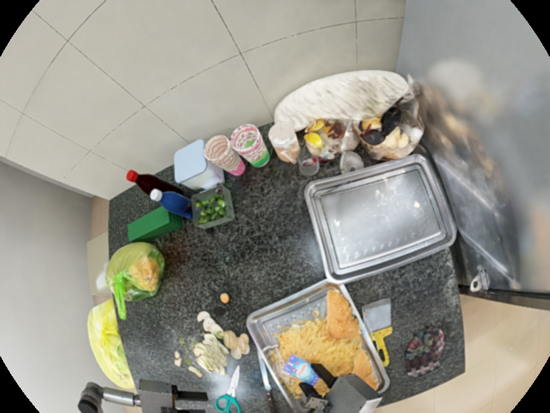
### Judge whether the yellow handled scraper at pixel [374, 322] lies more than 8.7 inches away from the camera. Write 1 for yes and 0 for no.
1

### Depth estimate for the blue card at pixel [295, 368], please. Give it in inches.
15.5 inches

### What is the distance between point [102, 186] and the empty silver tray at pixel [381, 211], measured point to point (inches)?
42.8 inches

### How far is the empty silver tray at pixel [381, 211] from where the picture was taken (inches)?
21.1 inches

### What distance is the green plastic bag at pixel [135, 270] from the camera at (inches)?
23.7 inches

